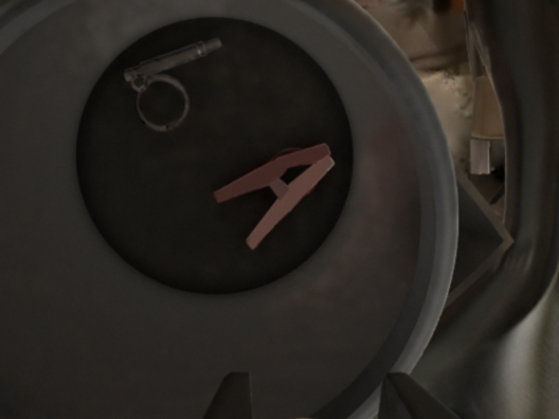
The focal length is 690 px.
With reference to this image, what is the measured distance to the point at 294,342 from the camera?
9.44 inches

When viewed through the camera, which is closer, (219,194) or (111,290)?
(111,290)

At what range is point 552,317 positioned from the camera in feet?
0.937

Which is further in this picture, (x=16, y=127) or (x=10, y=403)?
(x=16, y=127)

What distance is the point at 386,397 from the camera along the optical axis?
91 mm

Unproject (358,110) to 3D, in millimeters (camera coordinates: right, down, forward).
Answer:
(32, -40, 286)

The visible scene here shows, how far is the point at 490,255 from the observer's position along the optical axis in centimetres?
16.7

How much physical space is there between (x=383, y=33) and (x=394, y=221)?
8.8cm

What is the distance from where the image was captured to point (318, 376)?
7.72 inches

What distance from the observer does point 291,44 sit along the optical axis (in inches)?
13.07

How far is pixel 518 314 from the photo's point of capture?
284 mm

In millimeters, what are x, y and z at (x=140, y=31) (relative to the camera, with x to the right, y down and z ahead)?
(-61, -79, 303)

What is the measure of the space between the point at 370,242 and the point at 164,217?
12.6cm

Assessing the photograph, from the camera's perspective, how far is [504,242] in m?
0.166

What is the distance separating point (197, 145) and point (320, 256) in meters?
0.080

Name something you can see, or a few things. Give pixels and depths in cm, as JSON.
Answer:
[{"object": "pink clip", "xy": [247, 184], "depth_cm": 33.3}]

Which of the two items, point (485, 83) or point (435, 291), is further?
point (485, 83)

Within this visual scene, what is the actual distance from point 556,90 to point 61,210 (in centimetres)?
21.3
